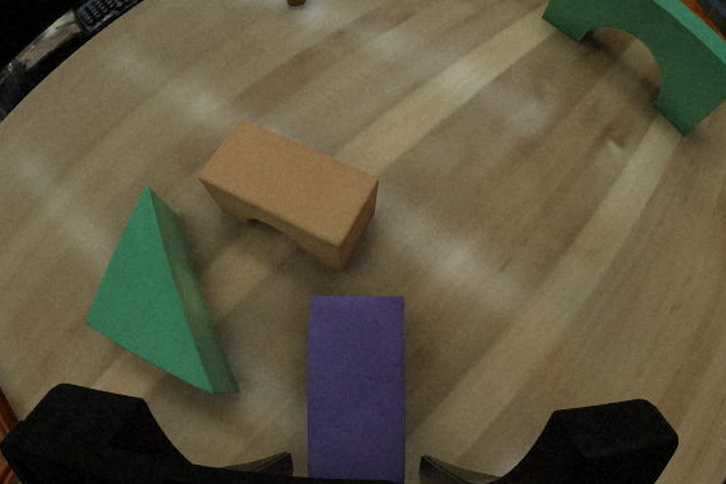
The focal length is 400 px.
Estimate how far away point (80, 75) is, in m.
0.233
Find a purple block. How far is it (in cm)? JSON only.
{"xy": [341, 443], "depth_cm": 13.9}
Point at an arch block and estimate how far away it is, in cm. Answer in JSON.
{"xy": [310, 202], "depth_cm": 16.7}
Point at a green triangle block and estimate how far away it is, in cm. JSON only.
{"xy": [167, 328], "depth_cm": 14.9}
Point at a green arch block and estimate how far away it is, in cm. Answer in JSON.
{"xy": [685, 89], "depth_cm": 21.3}
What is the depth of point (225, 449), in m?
0.169
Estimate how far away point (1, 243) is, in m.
0.191
